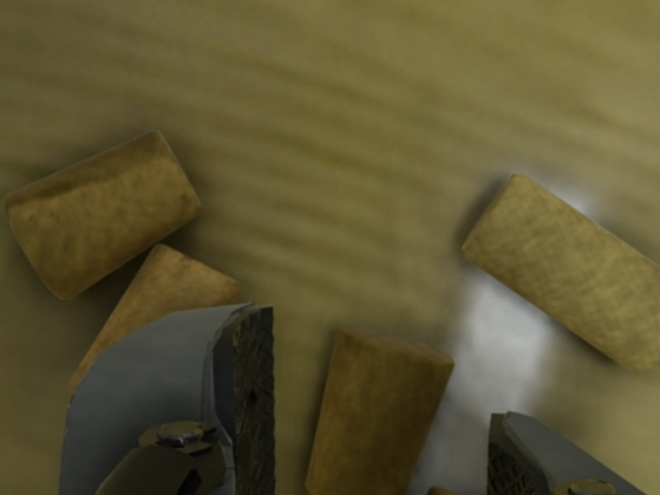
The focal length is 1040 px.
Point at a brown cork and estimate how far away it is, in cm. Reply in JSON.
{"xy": [377, 409], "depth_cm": 18.1}
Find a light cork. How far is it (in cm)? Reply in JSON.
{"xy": [608, 286], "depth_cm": 18.4}
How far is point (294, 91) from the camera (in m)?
0.207
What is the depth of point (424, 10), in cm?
20.8
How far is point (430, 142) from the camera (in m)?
0.206
